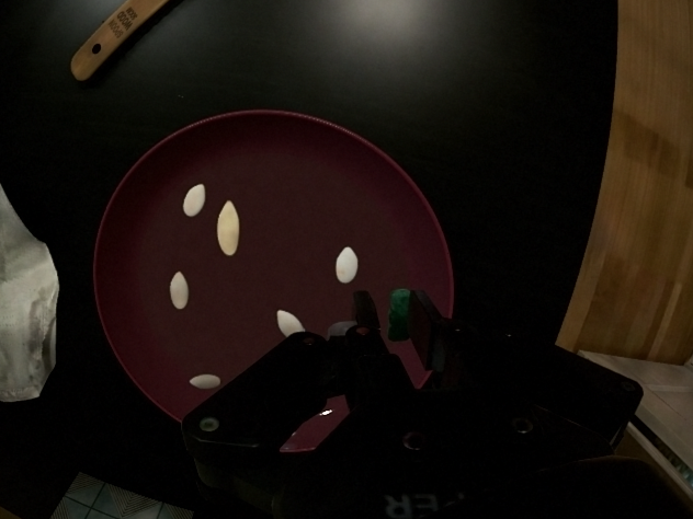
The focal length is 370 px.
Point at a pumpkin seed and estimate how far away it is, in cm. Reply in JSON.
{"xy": [345, 273], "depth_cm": 18.5}
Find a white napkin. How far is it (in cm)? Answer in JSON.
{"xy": [8, 350], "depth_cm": 18.9}
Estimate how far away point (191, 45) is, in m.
0.158
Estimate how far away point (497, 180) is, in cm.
18.3
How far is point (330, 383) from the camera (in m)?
0.119
